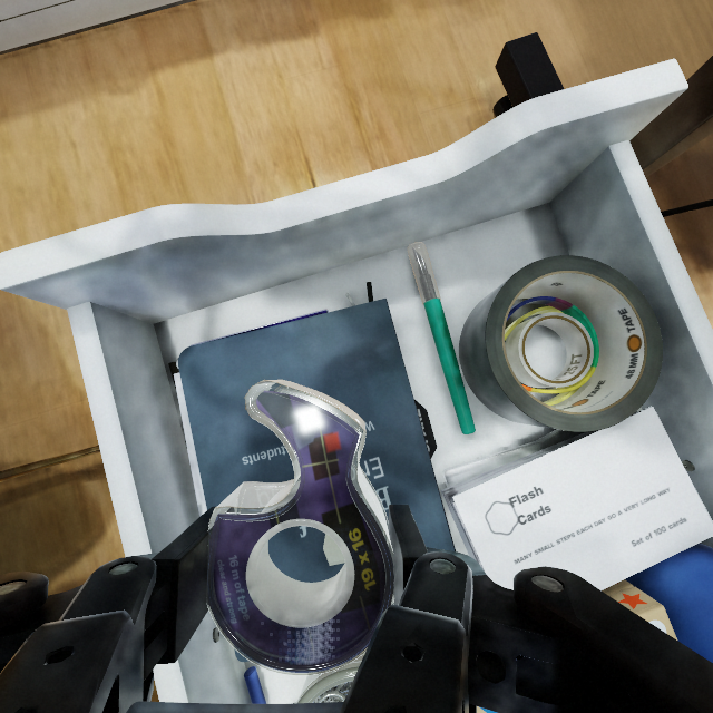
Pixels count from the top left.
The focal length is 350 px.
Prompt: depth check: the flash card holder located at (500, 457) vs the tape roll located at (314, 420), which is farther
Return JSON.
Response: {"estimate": "flash card holder"}

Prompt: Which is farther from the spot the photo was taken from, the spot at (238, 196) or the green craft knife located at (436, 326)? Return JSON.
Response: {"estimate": "spot at (238, 196)"}

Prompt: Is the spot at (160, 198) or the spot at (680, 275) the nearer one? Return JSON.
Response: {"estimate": "spot at (680, 275)"}

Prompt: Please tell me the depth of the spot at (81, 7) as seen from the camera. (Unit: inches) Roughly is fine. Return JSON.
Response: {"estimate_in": 30}

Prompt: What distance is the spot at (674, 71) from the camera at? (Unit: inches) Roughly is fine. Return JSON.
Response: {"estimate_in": 6}

